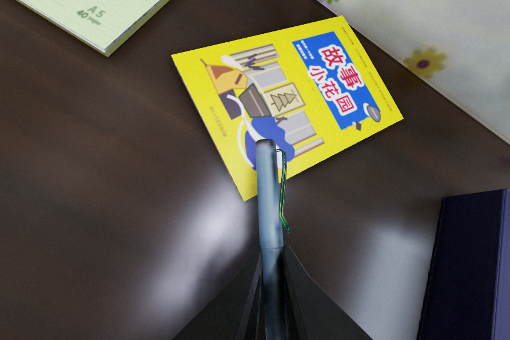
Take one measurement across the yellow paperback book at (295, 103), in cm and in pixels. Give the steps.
Actual size ≈ 14.4 cm
Opposite edges: (260, 34), (323, 159)
Apparent size = sqrt((323 - 260)^2 + (159 - 34)^2) = 140 px
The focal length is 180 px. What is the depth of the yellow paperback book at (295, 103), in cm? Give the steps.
Distance from the camera = focal length * actual size / apparent size = 180 * 14.4 / 140 = 18.5 cm
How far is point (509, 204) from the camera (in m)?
0.16
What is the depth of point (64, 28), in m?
0.15
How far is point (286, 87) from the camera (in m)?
0.18
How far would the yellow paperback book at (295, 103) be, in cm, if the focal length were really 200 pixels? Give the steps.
Distance from the camera = focal length * actual size / apparent size = 200 * 14.4 / 140 = 20.6 cm
